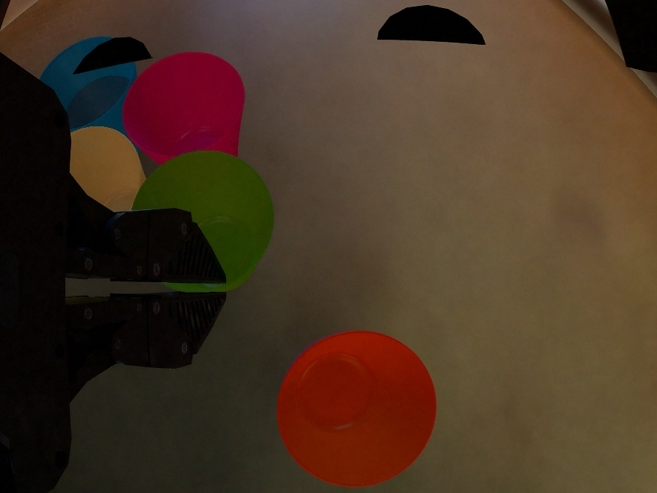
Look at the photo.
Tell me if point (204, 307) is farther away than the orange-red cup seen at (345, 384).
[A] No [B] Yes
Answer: A
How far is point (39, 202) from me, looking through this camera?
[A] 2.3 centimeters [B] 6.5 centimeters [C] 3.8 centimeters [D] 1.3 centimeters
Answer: B
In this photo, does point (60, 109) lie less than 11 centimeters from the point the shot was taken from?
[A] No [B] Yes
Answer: B
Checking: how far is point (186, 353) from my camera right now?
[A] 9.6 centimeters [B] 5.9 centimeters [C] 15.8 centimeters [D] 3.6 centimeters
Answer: C
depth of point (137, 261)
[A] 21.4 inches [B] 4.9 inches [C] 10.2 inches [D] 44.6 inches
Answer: B
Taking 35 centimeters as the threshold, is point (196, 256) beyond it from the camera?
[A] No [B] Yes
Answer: A
